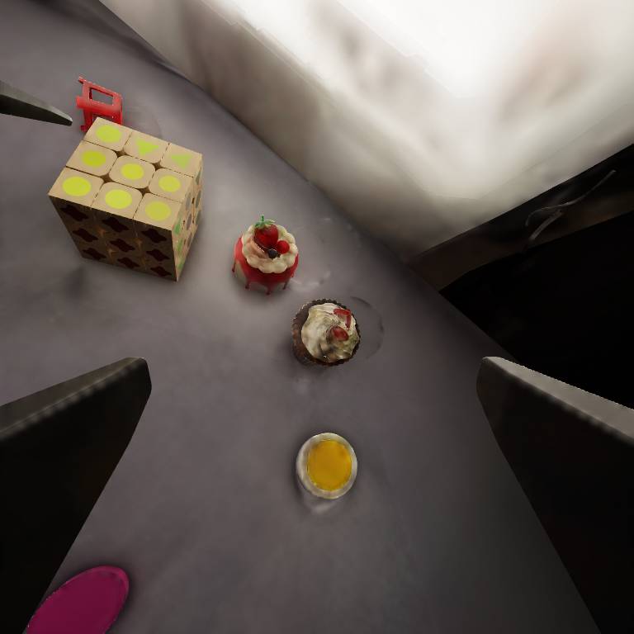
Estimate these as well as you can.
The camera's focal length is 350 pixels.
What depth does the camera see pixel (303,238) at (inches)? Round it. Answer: 16 in
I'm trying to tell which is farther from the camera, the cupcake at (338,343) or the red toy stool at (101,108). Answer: the red toy stool
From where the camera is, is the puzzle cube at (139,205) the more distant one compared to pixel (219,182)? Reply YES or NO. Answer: NO
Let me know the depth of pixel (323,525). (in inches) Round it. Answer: 12 in
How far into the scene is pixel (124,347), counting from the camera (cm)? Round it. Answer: 31 cm
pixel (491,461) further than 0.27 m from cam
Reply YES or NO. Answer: YES
